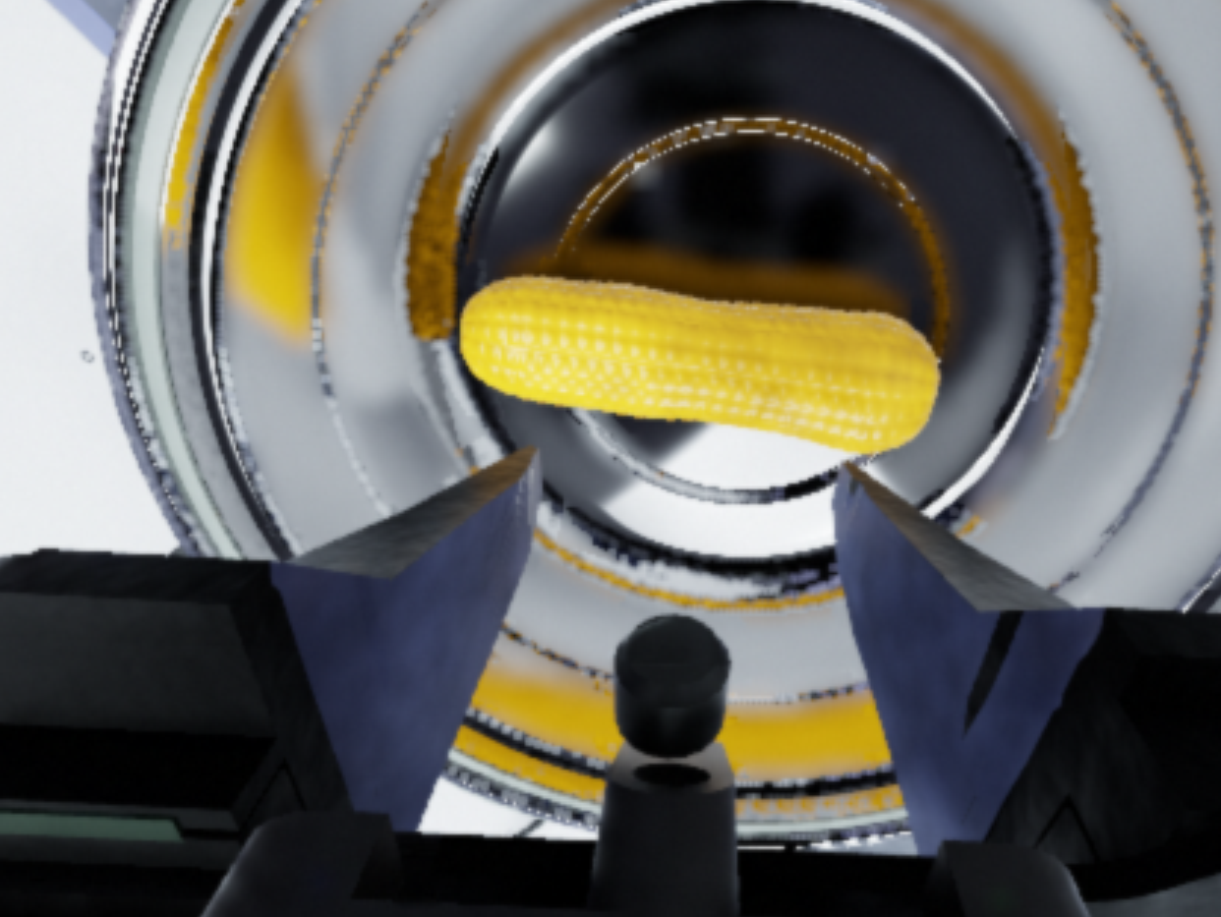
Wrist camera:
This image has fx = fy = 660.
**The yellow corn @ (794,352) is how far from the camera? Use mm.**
around 171 mm

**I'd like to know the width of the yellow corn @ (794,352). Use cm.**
around 3.2 cm

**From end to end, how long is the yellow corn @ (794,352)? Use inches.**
around 5.0 in

